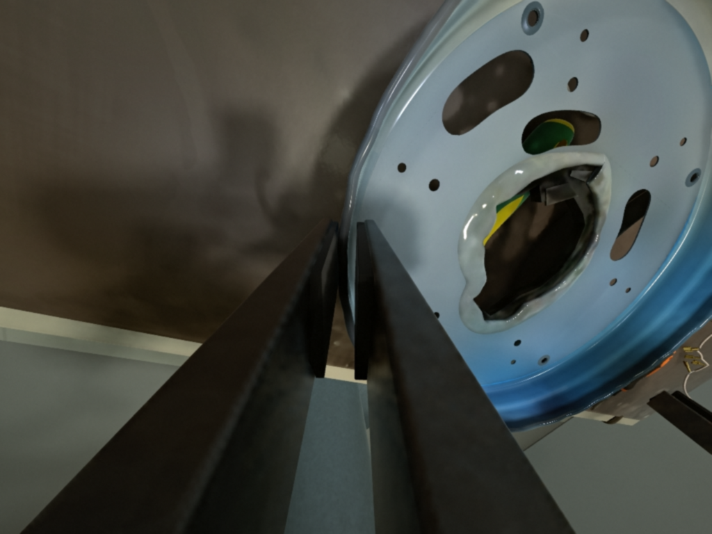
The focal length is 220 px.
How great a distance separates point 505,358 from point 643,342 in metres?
0.092

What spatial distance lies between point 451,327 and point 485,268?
8.9cm

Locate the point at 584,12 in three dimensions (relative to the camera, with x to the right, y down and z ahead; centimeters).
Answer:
(9.4, -10.5, 9.1)

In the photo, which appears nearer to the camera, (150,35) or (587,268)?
(150,35)

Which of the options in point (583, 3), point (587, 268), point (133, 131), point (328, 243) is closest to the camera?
point (328, 243)

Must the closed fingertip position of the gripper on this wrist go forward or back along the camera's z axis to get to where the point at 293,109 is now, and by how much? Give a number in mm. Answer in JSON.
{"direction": "forward", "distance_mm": 24}

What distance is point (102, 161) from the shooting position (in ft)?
0.369

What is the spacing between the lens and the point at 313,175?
13.5cm

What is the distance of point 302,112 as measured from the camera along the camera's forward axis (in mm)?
121

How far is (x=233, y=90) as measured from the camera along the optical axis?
111 millimetres

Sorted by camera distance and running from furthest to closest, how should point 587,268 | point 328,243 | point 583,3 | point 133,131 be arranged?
point 587,268
point 133,131
point 583,3
point 328,243

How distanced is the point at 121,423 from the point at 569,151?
1.664 metres

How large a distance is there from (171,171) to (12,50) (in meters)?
0.063

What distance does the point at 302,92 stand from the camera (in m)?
0.117

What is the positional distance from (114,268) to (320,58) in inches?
6.73

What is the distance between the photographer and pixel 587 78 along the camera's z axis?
0.330 ft

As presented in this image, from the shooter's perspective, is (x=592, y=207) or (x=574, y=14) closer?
(x=574, y=14)

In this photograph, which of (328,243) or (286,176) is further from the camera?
(286,176)

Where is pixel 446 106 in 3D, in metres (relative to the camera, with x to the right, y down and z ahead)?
(0.055, -0.098, 0.134)

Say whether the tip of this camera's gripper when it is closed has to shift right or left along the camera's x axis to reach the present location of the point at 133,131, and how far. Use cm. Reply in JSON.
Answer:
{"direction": "left", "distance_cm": 10.8}

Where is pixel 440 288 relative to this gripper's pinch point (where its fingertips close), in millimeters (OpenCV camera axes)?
(52, 18, 31)

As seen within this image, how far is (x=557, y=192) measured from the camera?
11.7cm

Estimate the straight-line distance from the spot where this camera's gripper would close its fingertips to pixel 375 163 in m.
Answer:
0.041

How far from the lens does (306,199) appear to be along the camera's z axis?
0.140 metres

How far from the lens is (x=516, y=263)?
0.666ft

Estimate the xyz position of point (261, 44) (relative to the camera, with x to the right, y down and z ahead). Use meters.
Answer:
(-0.046, -0.107, 0.106)

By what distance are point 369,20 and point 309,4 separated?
0.029m
